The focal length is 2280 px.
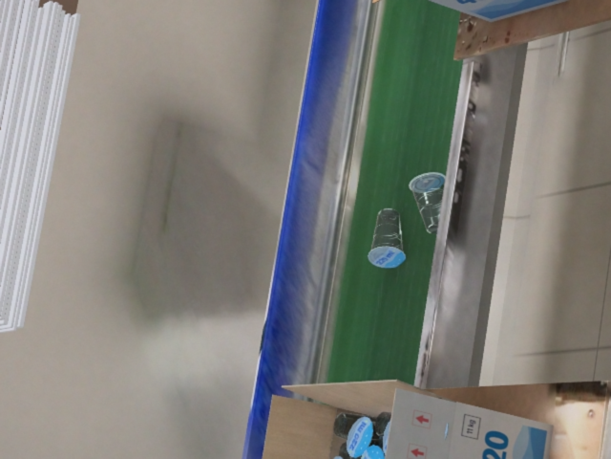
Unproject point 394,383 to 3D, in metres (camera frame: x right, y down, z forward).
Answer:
(0.123, 0.212, 3.131)

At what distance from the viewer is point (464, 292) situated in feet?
11.890

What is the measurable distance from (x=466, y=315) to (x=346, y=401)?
35.5cm

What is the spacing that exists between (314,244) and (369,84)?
303mm

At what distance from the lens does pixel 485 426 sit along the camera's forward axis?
3177 millimetres

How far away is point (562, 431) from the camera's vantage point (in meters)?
3.218

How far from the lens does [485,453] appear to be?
3174 mm

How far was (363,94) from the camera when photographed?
4.031 m

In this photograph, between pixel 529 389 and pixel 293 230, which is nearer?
pixel 529 389

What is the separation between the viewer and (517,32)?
140.25 inches

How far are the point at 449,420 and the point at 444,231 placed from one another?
0.553 metres

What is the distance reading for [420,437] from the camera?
10.233 feet

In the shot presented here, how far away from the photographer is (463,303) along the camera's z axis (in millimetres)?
3621

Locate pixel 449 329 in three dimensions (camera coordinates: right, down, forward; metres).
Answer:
(0.227, 0.158, 3.604)

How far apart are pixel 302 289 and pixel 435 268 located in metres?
0.402

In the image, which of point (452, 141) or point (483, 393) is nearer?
point (483, 393)
